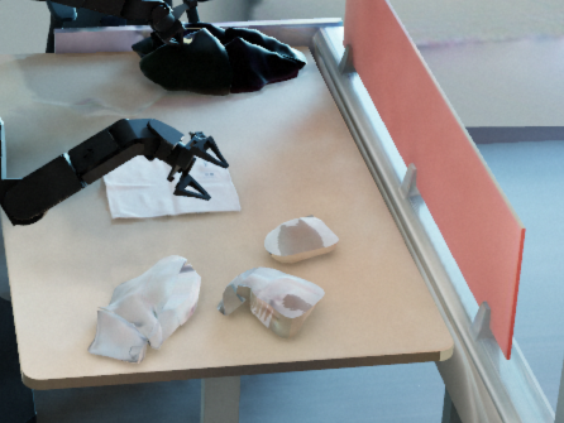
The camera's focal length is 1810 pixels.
Given 200 cm, is the crumpled cloth at (173, 287) nearer the camera than that?
A: No B: Yes
A
what is distance of the spot at (254, 159) to the camera
A: 310 cm B: 450 cm
B
From the viewpoint of this shot, is the crumpled black fabric at (190, 66) under 230 cm away?
A: Yes B: No
B
hey which is further back, the spot at (417, 333) or the spot at (371, 19)
A: the spot at (417, 333) B: the spot at (371, 19)
B
how far away is the spot at (512, 403) from the camera in this shot
A: 356 cm B: 240 cm
A
From where the camera stands, is the spot at (358, 41) or the spot at (299, 322) closer?
A: the spot at (299, 322) B: the spot at (358, 41)
A
